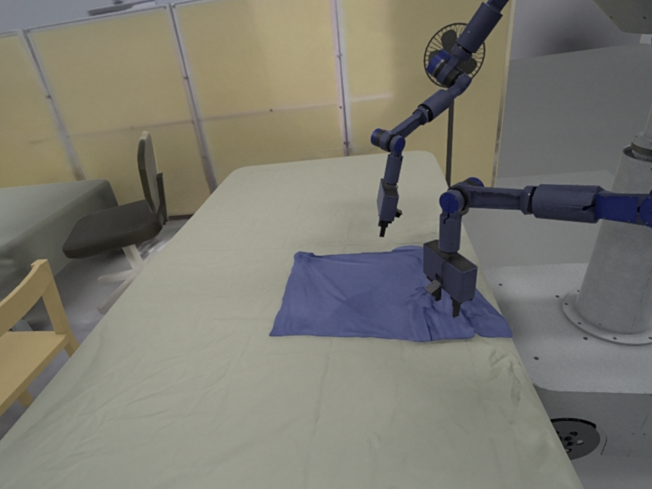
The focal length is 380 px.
the spot at pixel [538, 367] z-depth (centimetres): 102.1
true distance the office chair at [116, 236] to the spot at pixel [557, 373] (centimetres): 186.7
distance from camera to the office chair at [116, 236] (centimetres): 182.4
the spot at pixel [574, 408] z-depth (centimetres): 98.1
